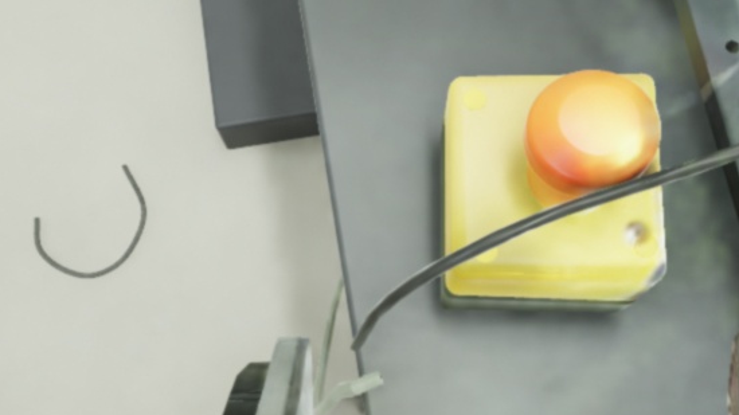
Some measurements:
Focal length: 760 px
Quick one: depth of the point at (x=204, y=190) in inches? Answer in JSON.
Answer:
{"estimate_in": 45.0}
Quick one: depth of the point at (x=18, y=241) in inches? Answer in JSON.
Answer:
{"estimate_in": 44.1}
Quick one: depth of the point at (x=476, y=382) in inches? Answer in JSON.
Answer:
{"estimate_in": 11.4}
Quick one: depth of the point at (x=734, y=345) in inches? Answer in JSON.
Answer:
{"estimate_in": 6.1}
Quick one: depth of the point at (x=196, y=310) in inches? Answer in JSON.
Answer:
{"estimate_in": 43.1}
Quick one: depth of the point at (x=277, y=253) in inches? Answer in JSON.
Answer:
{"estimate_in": 44.0}
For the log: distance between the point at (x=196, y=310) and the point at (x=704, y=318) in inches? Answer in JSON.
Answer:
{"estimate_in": 35.0}
